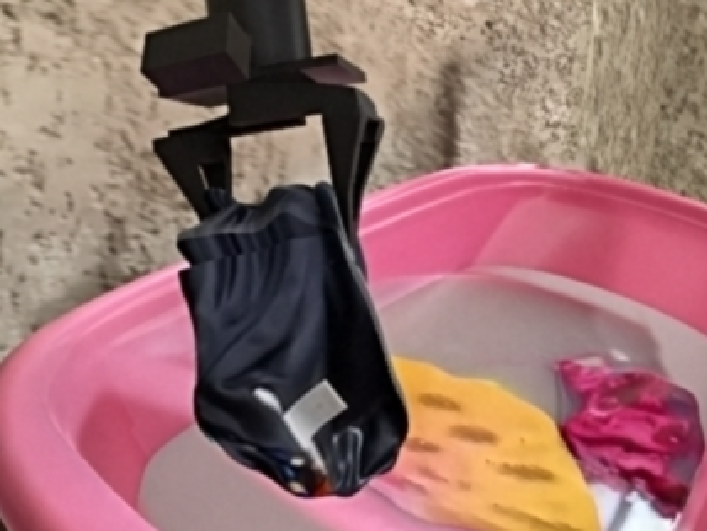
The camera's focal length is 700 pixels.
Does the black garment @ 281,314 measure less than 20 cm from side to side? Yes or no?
Yes.
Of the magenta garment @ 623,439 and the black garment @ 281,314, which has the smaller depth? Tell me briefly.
I'd say the black garment.
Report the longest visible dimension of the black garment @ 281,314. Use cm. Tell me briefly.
Approximately 15.7 cm.
